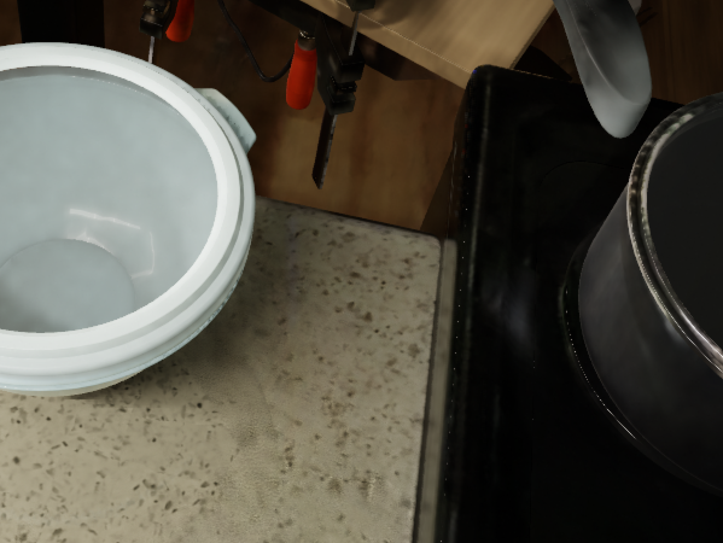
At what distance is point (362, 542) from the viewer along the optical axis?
51.0 centimetres

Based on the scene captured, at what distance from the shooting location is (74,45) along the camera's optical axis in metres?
0.523

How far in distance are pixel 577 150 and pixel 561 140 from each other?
1.1cm

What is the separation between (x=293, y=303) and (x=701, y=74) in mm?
1682

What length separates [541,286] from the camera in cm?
55.8

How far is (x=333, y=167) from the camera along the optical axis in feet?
5.734

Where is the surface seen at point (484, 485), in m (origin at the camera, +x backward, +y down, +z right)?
(-0.478, 0.098, 0.056)

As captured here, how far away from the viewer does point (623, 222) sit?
47.6cm

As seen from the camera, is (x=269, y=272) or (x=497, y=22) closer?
(x=269, y=272)

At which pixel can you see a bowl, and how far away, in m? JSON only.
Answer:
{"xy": [51, 393], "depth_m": 0.469}

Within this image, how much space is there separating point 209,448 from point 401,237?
0.574 feet

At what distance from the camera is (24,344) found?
42.4 centimetres

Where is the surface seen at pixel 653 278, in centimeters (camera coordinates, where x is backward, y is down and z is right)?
(-44.3, 0.3, 12.3)

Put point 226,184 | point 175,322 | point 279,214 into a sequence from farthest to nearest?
point 279,214 → point 226,184 → point 175,322

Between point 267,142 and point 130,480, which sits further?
point 267,142

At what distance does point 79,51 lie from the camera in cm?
51.6

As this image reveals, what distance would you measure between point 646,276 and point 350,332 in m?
0.183

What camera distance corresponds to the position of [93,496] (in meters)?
0.496
